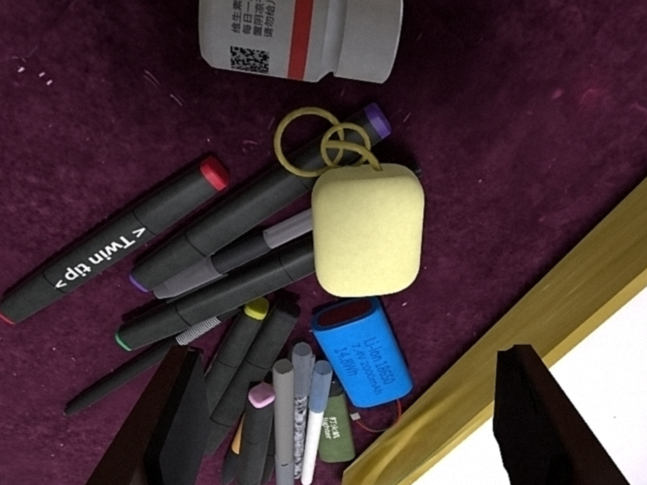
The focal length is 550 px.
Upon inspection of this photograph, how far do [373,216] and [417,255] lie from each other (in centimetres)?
2.9

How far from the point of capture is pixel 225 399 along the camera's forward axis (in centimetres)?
30.8

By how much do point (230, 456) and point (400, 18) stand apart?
28.3 cm

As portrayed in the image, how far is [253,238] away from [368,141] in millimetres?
71

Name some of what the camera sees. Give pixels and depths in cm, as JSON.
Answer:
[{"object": "yellow earbud case", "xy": [352, 242], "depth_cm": 22.1}, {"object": "blue battery pack", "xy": [367, 327], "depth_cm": 27.2}, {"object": "white pill bottle", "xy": [294, 25], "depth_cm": 17.3}, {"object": "pen", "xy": [282, 230], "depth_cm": 24.8}]

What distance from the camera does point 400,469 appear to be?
311 mm

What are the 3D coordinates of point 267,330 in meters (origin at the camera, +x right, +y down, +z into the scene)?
(-0.029, 0.045, 0.275)

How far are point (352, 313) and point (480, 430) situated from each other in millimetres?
139

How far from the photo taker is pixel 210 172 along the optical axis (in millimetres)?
228

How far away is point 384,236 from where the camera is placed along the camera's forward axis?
0.726 feet

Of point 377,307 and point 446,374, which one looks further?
point 446,374

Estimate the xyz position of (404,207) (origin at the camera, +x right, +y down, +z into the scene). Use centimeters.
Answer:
(3.2, -1.4, 21.6)

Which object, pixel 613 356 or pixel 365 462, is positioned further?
pixel 365 462

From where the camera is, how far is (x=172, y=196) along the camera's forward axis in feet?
0.764

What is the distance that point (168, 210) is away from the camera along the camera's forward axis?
236 millimetres

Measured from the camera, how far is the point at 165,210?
0.236 meters

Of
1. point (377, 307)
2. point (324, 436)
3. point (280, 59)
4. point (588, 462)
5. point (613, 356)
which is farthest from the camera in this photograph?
point (324, 436)

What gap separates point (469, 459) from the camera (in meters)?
0.360
